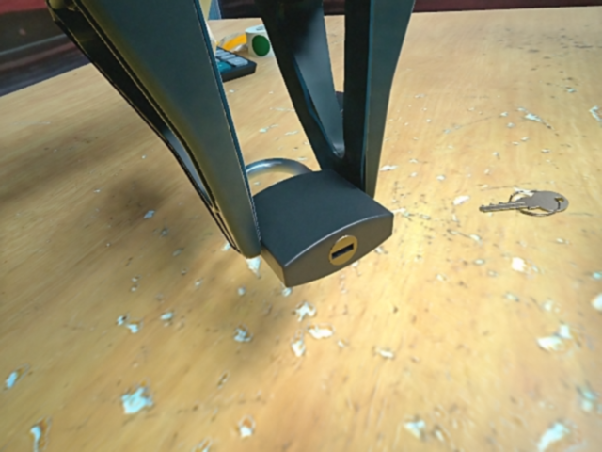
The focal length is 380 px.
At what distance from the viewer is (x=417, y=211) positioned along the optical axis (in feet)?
0.63

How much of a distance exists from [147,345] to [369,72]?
0.13 m

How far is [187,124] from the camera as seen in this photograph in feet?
0.23

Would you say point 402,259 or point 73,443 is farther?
point 402,259

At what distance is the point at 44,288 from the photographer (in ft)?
0.58

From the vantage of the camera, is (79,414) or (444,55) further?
(444,55)

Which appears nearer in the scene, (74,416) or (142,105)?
(142,105)

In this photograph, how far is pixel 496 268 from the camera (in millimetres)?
155

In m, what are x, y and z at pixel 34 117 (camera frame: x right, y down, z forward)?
(-0.275, -0.112, 0.388)

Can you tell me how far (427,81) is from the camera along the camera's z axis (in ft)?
1.11

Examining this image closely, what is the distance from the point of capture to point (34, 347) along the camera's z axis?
0.495 ft

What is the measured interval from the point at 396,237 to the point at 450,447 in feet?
0.30

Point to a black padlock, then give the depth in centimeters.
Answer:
[333,211], 9.3 centimeters

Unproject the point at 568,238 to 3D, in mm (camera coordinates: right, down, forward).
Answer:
(116, 6, 163)

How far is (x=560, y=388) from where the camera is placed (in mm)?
114

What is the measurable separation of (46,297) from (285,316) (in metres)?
0.11

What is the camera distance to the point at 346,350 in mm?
133
